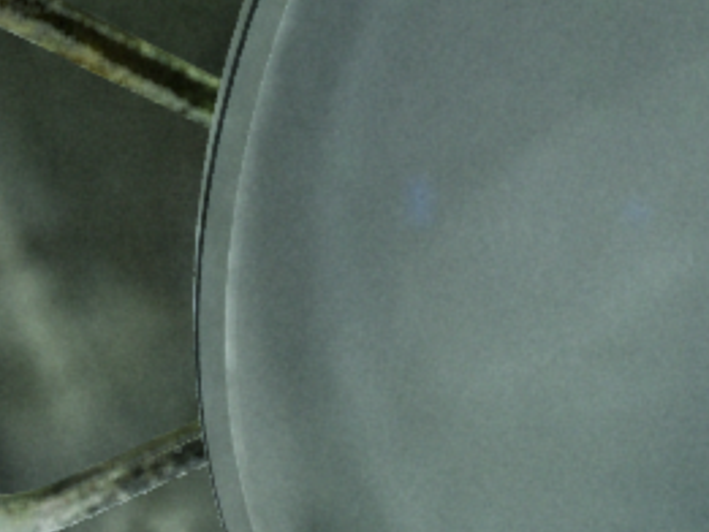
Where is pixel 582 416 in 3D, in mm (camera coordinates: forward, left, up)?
(222, -39, -26)

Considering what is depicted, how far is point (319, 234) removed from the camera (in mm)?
186

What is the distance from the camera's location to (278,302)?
0.181 meters

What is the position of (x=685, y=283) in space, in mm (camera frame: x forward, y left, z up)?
(221, -56, -3)

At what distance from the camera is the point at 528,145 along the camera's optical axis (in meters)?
0.198

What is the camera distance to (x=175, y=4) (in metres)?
0.228

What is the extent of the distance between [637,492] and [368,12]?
106mm

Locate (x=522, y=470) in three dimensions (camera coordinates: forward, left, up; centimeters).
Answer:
(22.2, -2.9, -3.5)

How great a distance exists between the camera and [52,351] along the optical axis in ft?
0.799

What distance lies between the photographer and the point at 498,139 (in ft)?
0.641

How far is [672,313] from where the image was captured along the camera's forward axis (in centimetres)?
22.2

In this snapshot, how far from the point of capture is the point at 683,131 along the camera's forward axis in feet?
0.684

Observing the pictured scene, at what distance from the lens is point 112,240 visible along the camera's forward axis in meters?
0.240
